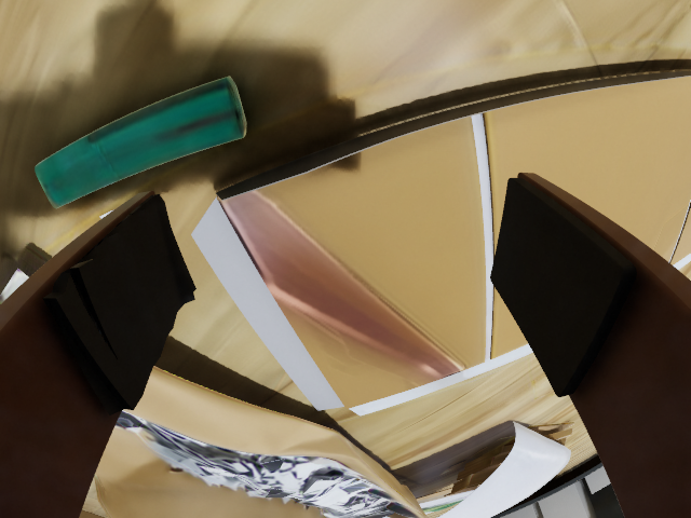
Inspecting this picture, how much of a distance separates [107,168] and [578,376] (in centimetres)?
14.8

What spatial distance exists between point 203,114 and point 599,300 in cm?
11.4

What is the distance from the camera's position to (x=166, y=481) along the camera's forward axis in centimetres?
21.3

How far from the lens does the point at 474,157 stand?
12.8cm

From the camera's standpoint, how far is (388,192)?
0.13m

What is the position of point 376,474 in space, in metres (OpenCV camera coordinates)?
(0.027, 0.191, 0.249)

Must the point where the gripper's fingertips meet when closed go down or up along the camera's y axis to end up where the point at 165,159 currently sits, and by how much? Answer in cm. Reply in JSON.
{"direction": "up", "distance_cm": 3.1}

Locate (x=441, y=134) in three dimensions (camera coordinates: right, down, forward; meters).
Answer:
(0.038, -0.049, 0.120)

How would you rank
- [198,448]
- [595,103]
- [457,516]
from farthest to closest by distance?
[457,516] > [198,448] > [595,103]

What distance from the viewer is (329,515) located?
0.35 meters

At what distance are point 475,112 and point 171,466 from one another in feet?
1.06

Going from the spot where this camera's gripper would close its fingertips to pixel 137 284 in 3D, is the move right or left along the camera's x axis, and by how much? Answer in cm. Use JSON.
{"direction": "left", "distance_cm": 3.6}

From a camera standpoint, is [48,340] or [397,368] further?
[397,368]

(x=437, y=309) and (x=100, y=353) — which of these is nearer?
(x=100, y=353)

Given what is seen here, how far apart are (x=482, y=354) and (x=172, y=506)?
295 mm

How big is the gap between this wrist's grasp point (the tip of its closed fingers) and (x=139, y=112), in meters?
0.09

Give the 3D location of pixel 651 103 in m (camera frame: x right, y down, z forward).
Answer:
(0.172, -0.088, 0.113)

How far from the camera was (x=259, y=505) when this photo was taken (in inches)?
10.83

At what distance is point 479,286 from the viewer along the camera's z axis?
0.18 metres

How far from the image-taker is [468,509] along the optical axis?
33.4 centimetres

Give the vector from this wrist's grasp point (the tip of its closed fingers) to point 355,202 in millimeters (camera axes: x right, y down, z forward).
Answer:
(6, -19, 67)

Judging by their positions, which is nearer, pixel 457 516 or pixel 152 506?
pixel 152 506

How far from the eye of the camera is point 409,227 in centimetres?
14.6

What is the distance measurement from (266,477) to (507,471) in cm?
29.9

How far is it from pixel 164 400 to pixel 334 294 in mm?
118

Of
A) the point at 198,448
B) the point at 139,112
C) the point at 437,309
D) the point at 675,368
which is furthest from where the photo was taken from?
the point at 198,448

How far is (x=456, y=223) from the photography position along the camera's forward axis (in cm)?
14.8
